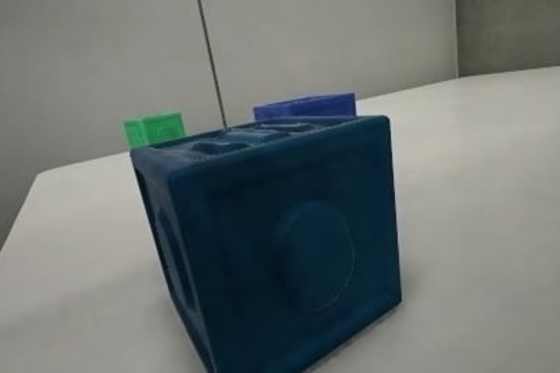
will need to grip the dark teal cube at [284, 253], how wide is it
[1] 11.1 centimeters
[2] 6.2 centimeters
2
